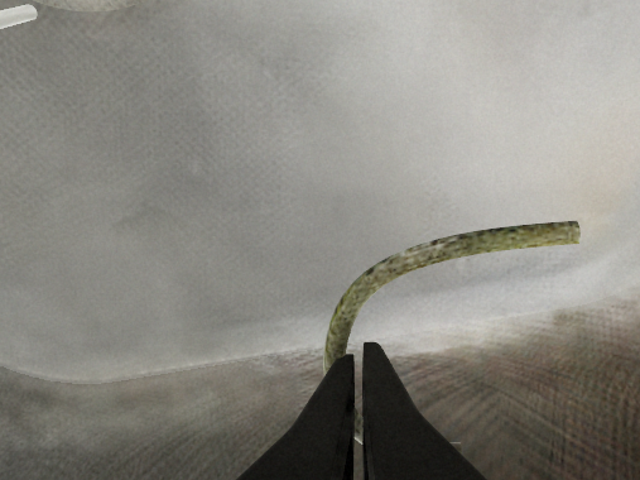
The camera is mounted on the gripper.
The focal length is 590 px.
Find the distance between the green vegetable strip at pixel (561, 230) and the camera. (Unit: m) Answer: 0.100 m, roughly.
Let me know the depth of point (533, 383). (Unit: m) Answer: It's roughly 0.211 m from the lens.
Estimate how far from the lens point (542, 320) is. (Unit: m) Answer: Roughly 0.221 m.
So how far away from us is point (487, 331) in this picture in m? Answer: Roughly 0.224 m from the viewpoint.
Which is the closer of the two, point (620, 372) or point (265, 378)? Answer: That's point (620, 372).
